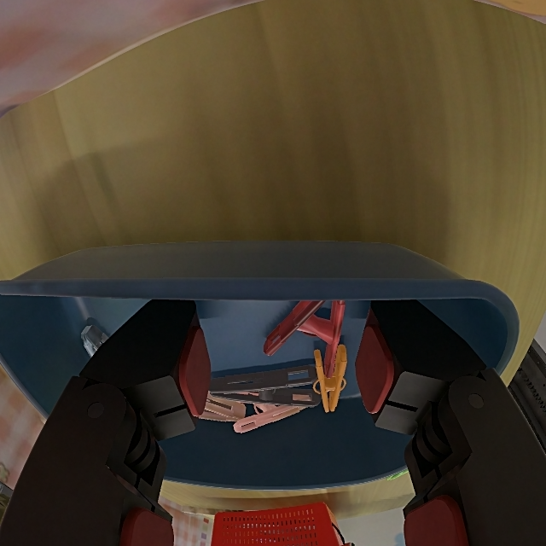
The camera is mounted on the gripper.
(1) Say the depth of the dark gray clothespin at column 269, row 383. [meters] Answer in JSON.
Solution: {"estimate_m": 0.161}
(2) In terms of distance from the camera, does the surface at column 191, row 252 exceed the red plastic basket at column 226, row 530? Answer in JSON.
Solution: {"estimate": false}
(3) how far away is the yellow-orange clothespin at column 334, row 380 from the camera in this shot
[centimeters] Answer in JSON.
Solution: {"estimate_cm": 16.2}
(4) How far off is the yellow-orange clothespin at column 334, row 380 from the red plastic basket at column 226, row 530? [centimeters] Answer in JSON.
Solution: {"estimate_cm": 44.0}
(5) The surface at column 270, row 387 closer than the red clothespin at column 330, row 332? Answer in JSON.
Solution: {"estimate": false}
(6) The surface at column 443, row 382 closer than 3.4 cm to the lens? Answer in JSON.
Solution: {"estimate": false}
